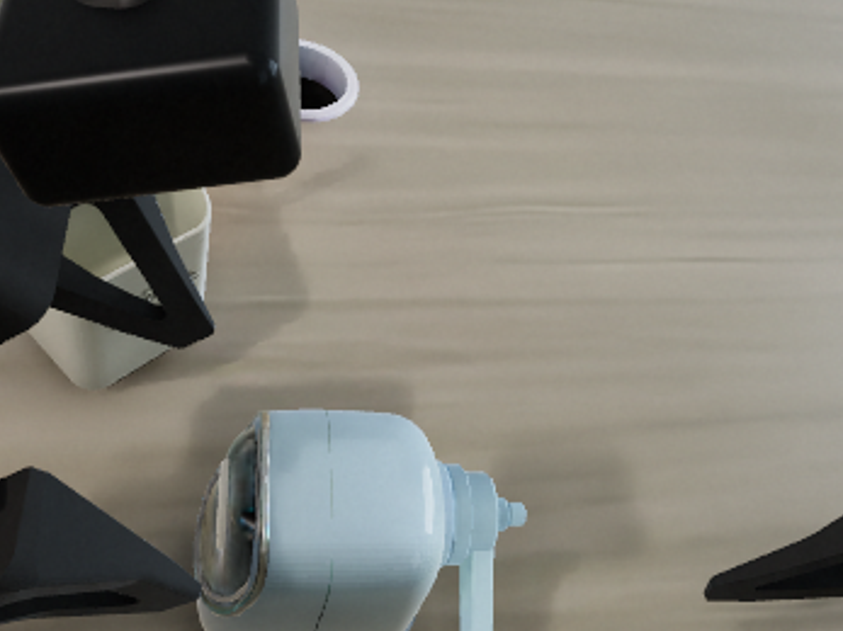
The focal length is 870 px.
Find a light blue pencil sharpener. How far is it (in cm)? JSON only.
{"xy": [295, 498], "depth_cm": 24.9}
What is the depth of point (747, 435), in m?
0.410
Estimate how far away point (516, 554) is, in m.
0.348
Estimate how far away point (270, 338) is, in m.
0.388
